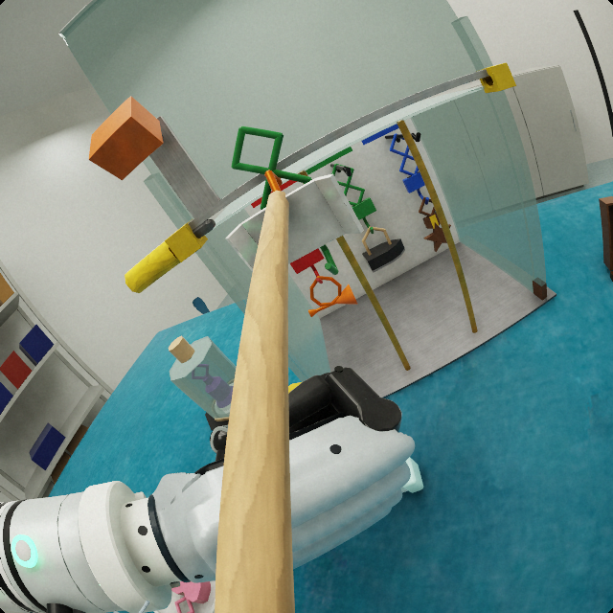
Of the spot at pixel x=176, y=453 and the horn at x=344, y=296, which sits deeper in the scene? spot at pixel x=176, y=453
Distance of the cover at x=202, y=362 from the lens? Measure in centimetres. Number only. 32.7
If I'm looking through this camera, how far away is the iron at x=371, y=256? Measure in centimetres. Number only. 36.6
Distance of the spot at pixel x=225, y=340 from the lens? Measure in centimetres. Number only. 58.8
